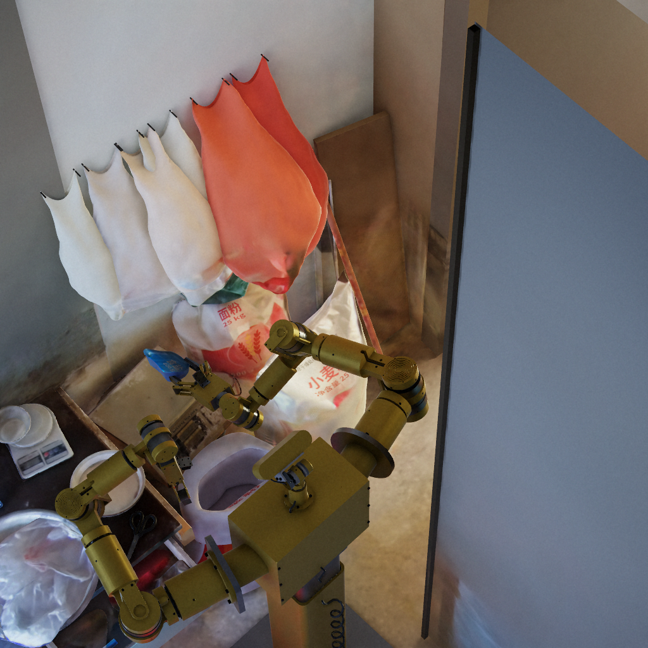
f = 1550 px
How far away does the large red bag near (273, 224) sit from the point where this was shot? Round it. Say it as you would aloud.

four hundred twelve centimetres

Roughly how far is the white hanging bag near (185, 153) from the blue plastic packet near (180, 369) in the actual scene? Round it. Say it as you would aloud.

seventy-one centimetres

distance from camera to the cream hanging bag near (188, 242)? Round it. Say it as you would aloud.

four hundred seven centimetres

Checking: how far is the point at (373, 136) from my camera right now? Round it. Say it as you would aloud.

four hundred sixty centimetres

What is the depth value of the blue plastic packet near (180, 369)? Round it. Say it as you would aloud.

four hundred forty-seven centimetres

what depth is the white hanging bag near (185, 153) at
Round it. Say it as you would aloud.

four hundred five centimetres

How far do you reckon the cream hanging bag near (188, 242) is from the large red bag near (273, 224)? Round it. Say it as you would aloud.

twenty-three centimetres

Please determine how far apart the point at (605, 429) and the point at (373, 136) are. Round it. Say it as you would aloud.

one hundred eighty-two centimetres

